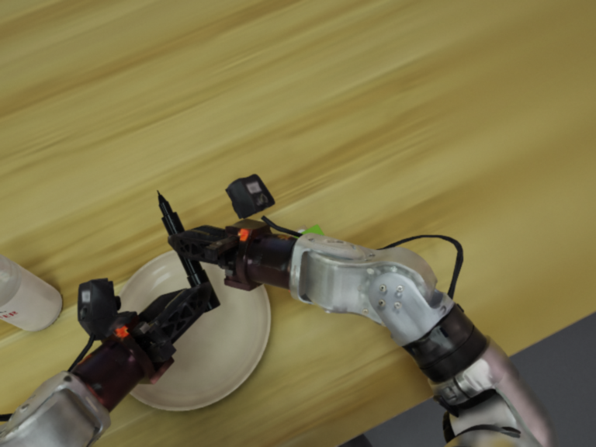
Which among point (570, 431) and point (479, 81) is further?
point (570, 431)

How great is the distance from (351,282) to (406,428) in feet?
3.233

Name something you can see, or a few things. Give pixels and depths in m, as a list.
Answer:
- black marker pen (171, 220): 0.495 m

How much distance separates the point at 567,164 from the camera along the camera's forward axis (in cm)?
65.0

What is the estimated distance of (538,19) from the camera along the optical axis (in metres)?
0.772

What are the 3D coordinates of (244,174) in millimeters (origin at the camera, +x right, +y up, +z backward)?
(-75, 68, -694)

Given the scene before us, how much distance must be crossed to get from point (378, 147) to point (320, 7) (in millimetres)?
304

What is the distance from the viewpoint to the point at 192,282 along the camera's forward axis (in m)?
0.495

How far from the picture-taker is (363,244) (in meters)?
0.627

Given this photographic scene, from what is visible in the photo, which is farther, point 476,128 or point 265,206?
point 476,128

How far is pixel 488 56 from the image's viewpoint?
0.748 m

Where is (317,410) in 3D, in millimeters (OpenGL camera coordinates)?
(21, -204, -542)

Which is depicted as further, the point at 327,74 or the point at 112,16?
the point at 112,16

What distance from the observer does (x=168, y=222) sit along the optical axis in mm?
495

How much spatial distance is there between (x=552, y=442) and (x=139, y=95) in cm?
70.5

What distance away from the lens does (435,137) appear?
2.265ft

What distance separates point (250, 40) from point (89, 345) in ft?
1.872

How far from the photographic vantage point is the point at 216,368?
1.869 feet
